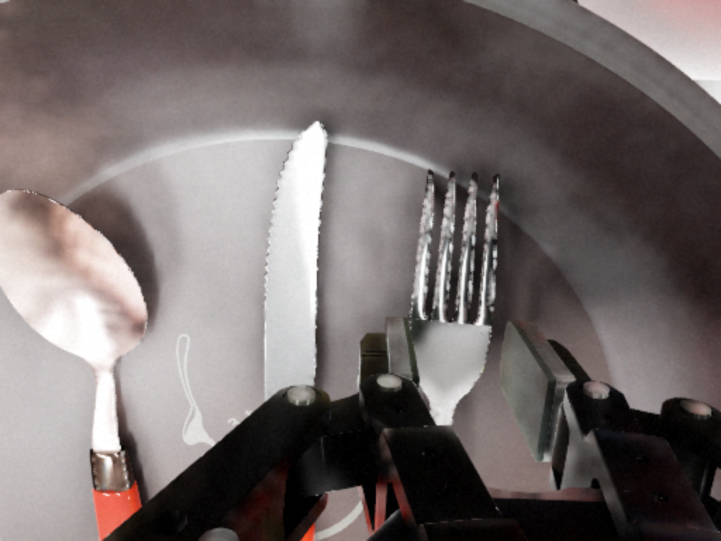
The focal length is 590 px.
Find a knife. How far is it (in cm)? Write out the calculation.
Location: (302, 261)
Edges: (266, 259), (318, 262)
Apparent span = √((318 - 266)² + (262 - 259)²) = 52 px
Physical span ≈ 1.5 cm
Distance = focal length × physical span / apparent span = 590 × 1.5 / 52 = 17.0 cm
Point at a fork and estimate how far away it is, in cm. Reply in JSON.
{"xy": [464, 341], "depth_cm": 17.1}
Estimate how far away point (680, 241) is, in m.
0.156
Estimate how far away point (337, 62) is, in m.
0.151
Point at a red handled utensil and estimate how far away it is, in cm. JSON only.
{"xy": [37, 230], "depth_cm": 15.9}
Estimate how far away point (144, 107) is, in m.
0.161
